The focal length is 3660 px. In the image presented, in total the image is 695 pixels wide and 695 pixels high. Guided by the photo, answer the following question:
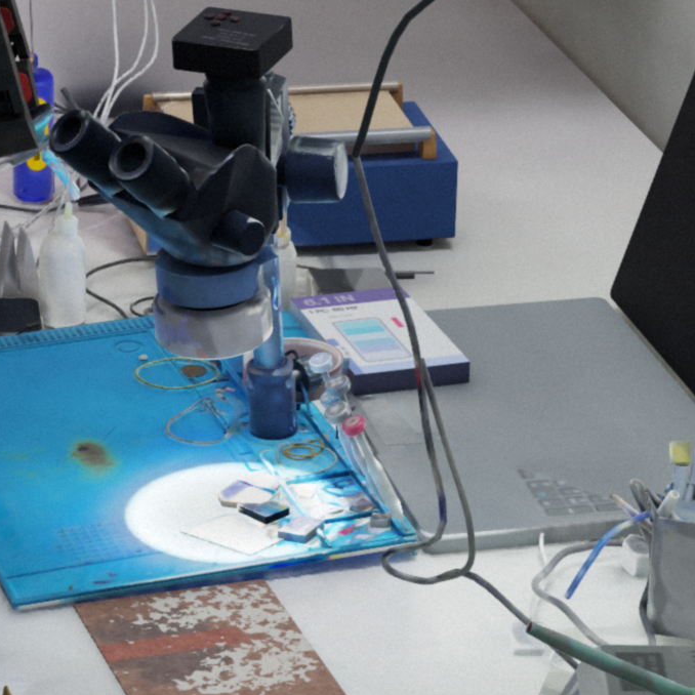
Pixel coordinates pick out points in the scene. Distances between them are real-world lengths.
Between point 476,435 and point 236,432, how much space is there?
198 millimetres

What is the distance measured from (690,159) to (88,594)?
757 millimetres

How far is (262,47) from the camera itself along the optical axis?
267.9cm

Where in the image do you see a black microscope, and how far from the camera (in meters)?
(214, 296), 2.754 meters

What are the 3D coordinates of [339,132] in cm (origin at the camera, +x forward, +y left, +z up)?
(338.4, 0.7, 19.9)

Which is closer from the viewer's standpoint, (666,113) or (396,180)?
(396,180)

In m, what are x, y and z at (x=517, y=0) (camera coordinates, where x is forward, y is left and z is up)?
(4.237, -0.197, 0.403)

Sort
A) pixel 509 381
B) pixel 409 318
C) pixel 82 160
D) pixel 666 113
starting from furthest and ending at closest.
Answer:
pixel 666 113, pixel 509 381, pixel 82 160, pixel 409 318

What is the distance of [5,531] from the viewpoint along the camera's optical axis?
2.857 m

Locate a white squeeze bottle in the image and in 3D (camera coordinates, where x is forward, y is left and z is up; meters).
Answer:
[68,301], at (3.235, 0.247, 0.040)

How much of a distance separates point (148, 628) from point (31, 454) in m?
0.306

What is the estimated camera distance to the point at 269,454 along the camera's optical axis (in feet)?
9.777

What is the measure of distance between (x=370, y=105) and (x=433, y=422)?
679 millimetres

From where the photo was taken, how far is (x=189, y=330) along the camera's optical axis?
9.070 ft

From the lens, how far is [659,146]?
3.805 meters

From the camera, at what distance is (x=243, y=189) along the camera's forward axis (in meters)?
2.711

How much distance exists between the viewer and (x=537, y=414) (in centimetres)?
306.3

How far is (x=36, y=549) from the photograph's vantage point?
2828 millimetres

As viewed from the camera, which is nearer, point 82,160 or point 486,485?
point 82,160
